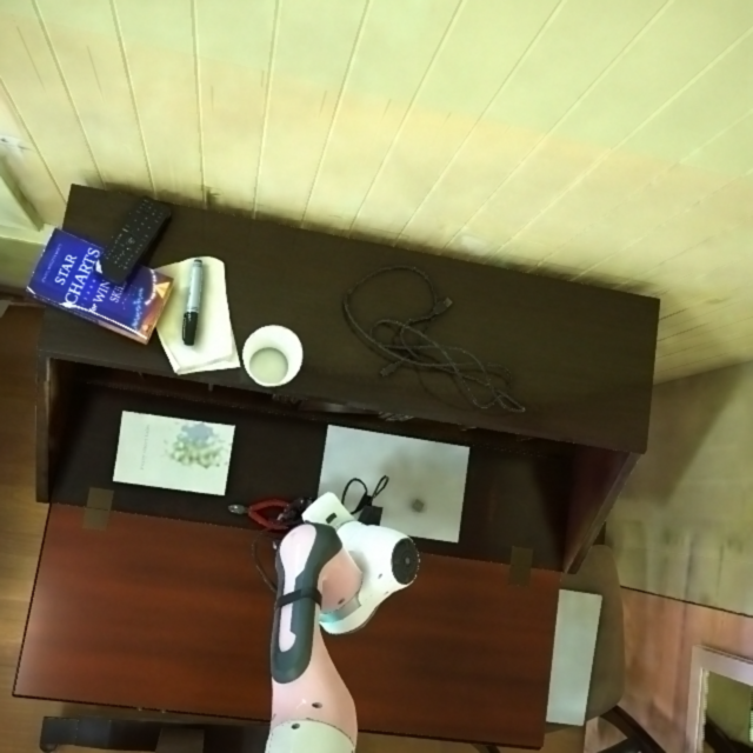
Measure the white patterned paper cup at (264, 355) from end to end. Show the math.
Actual size ≈ 8.9 cm
Endpoints: (243, 355), (302, 355)
Apparent size = 302 − 243 = 59 px
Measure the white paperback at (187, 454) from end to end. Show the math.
Actual size ≈ 19.7 cm
Endpoints: (117, 445), (229, 460)
Apparent size = √((229 − 117)² + (460 − 445)²) = 113 px
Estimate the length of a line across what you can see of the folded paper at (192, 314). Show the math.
Actual size ≈ 17.6 cm
Endpoints: (184, 261), (201, 370)
Apparent size = √((201 − 184)² + (370 − 261)²) = 110 px
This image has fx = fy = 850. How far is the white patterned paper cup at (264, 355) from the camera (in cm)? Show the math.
Depth = focal length × actual size / apparent size = 850 × 8.9 / 59 = 128.2 cm
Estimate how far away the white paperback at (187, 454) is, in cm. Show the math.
Depth = focal length × actual size / apparent size = 850 × 19.7 / 113 = 148.2 cm
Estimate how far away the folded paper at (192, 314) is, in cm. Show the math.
Depth = focal length × actual size / apparent size = 850 × 17.6 / 110 = 136.0 cm
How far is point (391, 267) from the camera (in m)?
1.41
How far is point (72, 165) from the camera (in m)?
1.33
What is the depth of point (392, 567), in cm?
125.7
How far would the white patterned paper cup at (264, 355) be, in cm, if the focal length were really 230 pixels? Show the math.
Depth = focal length × actual size / apparent size = 230 × 8.9 / 59 = 34.7 cm
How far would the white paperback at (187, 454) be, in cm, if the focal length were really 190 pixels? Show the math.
Depth = focal length × actual size / apparent size = 190 × 19.7 / 113 = 33.1 cm
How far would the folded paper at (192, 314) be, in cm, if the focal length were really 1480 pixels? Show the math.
Depth = focal length × actual size / apparent size = 1480 × 17.6 / 110 = 236.8 cm
